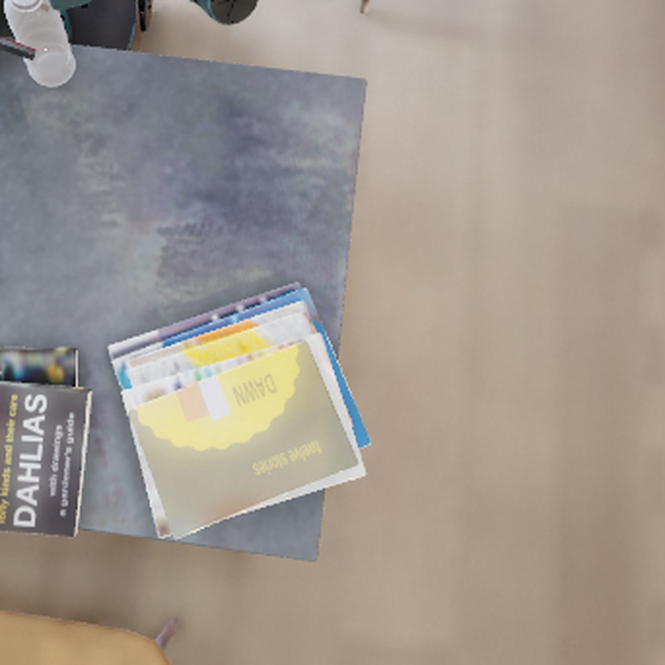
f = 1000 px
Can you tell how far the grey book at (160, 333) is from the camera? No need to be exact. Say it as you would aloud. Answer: One hundred fifteen centimetres
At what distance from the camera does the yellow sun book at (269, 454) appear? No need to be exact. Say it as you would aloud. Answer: One hundred five centimetres
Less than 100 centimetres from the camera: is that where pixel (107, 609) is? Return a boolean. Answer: False
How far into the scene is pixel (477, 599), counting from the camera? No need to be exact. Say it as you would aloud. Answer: One hundred ninety-one centimetres
